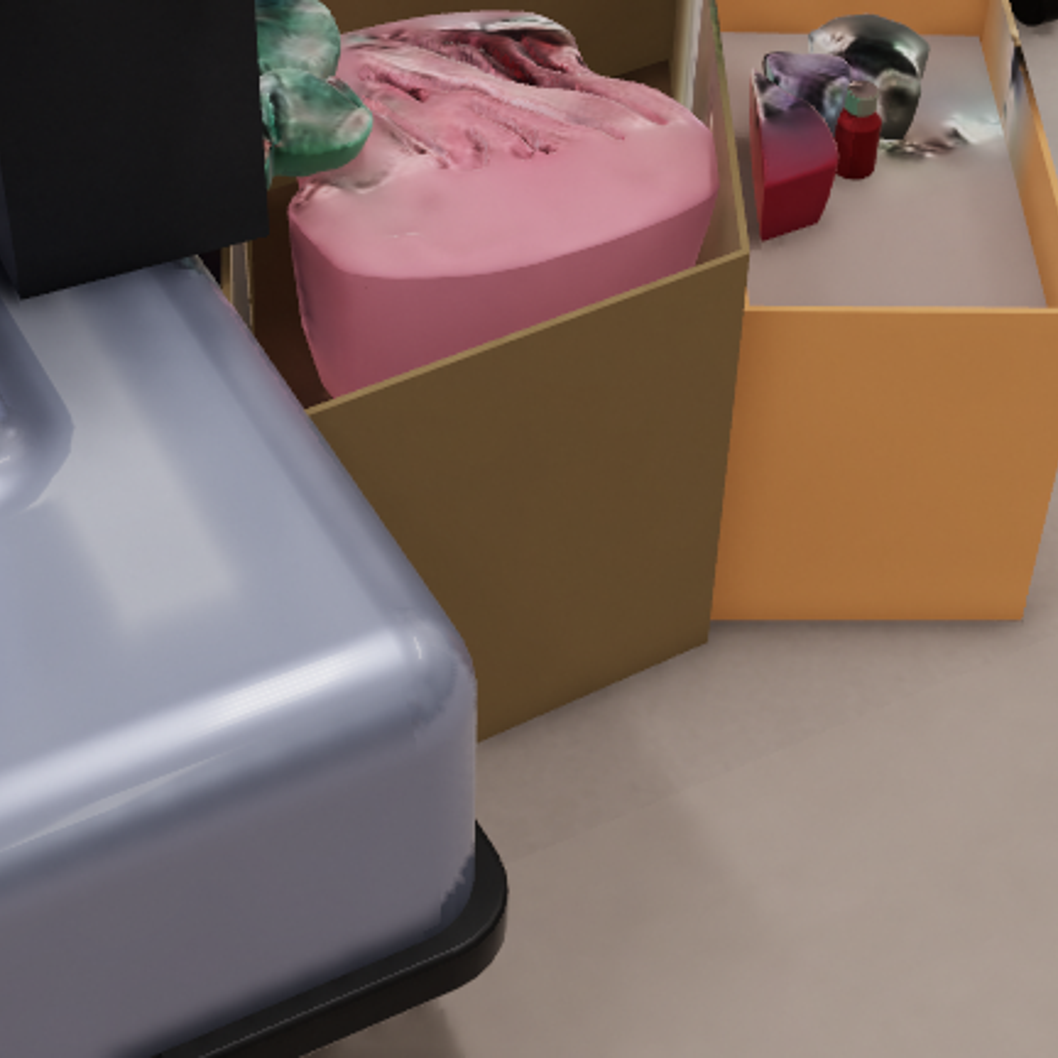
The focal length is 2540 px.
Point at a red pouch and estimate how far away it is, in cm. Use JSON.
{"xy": [787, 148], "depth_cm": 159.3}
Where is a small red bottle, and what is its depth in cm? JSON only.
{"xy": [860, 118], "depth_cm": 164.5}
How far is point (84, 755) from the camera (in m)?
1.134
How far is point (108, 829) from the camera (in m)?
1.131
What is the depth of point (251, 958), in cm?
123.8
